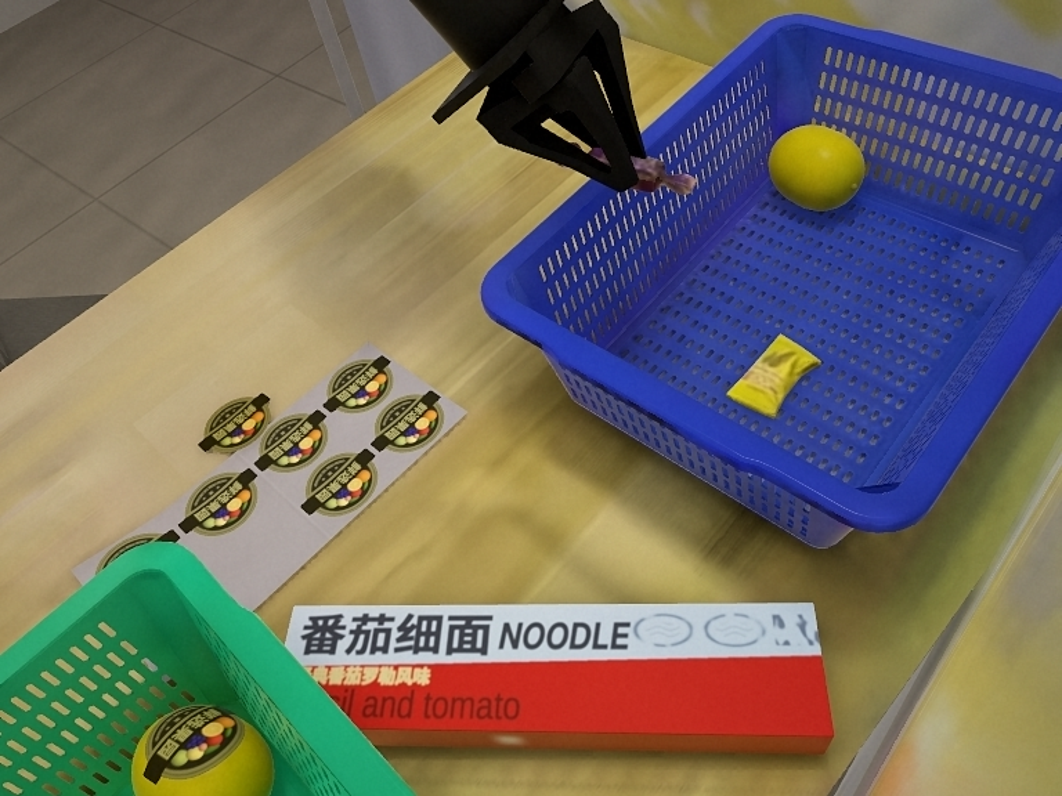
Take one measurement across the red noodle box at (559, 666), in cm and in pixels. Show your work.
Actual size ≈ 7.0 cm
Edge pixels: (559, 604), (559, 748)
Size in the image = 748 - 604 = 144 px
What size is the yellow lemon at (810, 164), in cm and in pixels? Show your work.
Actual size ≈ 6.9 cm
Edge pixels: (773, 145), (858, 188)
Size in the image = √((858 - 773)² + (188 - 145)²) = 95 px
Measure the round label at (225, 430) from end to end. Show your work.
Actual size ≈ 5.3 cm
Edge pixels: (200, 448), (266, 404)
Size in the image = √((266 - 200)² + (448 - 404)²) = 79 px
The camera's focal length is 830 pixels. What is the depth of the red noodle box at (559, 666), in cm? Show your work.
Depth = focal length · actual size / size in the image = 830 · 7.0 / 144 = 40.3 cm
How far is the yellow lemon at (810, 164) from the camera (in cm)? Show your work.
Depth = focal length · actual size / size in the image = 830 · 6.9 / 95 = 60.3 cm
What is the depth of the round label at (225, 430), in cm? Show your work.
Depth = focal length · actual size / size in the image = 830 · 5.3 / 79 = 55.7 cm
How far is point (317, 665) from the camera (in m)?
0.434
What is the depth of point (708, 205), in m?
0.600
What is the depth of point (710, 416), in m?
0.400
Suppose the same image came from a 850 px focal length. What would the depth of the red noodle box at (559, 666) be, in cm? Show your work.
Depth = focal length · actual size / size in the image = 850 · 7.0 / 144 = 41.3 cm
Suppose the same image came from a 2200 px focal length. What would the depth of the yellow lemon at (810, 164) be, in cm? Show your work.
Depth = focal length · actual size / size in the image = 2200 · 6.9 / 95 = 159.8 cm
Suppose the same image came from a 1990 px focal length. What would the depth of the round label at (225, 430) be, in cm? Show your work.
Depth = focal length · actual size / size in the image = 1990 · 5.3 / 79 = 133.5 cm
